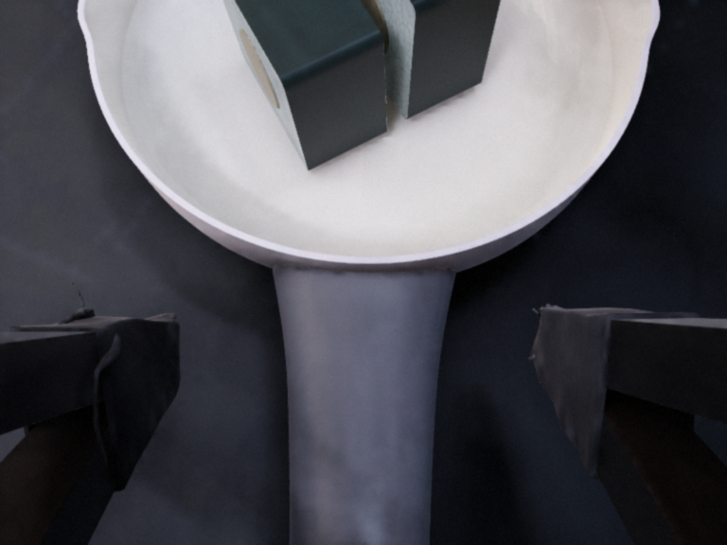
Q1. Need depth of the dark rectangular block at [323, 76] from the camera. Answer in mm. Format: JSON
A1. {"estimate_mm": 126}

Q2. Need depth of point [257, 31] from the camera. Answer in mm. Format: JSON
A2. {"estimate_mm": 126}

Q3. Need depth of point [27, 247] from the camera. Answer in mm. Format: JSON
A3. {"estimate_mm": 157}

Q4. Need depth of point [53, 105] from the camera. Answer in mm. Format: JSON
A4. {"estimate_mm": 169}

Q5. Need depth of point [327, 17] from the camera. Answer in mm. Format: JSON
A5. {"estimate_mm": 126}

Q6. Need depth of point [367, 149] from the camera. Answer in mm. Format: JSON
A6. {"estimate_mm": 160}

